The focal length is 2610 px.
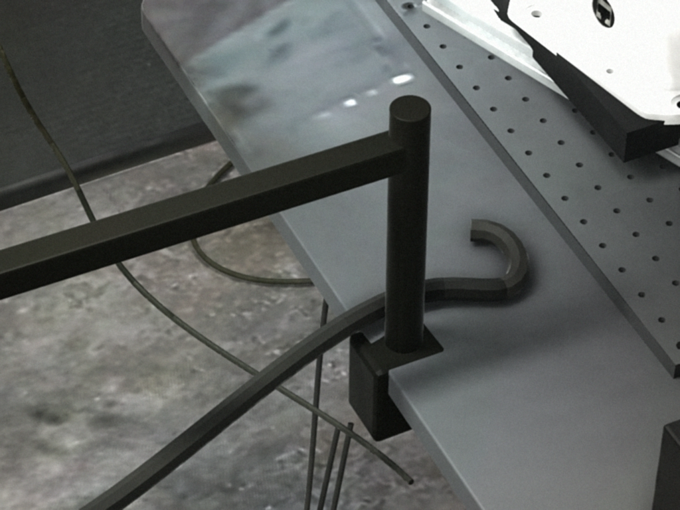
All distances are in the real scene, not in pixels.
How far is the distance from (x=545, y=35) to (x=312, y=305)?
121.7 centimetres

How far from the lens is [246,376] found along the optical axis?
9.495 ft

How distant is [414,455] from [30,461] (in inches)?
16.23

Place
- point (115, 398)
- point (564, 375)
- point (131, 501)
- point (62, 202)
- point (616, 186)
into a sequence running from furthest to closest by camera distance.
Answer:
point (62, 202) → point (115, 398) → point (616, 186) → point (564, 375) → point (131, 501)

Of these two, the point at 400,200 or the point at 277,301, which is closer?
the point at 400,200

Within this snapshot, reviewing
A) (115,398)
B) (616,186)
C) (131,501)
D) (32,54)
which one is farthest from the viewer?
(32,54)

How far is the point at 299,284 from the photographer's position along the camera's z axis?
300.1cm

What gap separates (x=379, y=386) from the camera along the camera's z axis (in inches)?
64.89

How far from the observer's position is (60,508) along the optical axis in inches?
108.27

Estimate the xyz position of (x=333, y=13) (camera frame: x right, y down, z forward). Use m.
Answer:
(-0.005, -0.176, 1.908)

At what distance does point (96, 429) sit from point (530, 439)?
128.9 centimetres

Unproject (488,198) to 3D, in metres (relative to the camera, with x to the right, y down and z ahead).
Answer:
(0.100, -0.038, 1.764)

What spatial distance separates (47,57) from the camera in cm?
329.5

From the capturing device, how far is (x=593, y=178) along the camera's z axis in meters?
1.760

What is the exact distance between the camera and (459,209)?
1755mm

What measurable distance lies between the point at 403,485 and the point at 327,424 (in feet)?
0.391

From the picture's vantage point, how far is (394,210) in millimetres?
1575

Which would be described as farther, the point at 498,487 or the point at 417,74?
the point at 417,74

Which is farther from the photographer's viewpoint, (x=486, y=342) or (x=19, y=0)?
(x=19, y=0)

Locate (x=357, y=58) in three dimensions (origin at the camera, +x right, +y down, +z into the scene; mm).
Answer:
(13, -141, 1871)

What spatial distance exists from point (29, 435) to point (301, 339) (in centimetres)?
32.9

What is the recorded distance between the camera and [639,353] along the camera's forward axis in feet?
5.441

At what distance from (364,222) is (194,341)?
1207 mm
